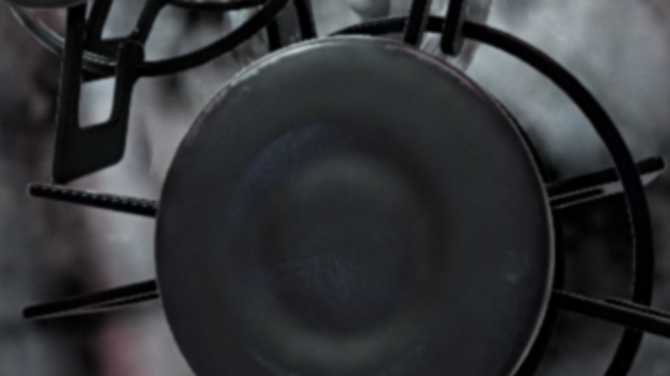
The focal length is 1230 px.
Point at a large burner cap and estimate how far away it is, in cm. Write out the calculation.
Location: (317, 273)
Edges: (153, 247), (551, 247)
Span in the image = 551 - 153 = 398 px
True span ≈ 9.9 cm
Depth = focal length · true span / span in the image = 1230 · 9.9 / 398 = 30.6 cm
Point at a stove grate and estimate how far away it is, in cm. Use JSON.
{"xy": [79, 156], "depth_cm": 36.8}
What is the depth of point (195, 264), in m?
0.309
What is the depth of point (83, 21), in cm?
36.7
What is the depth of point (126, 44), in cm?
39.2
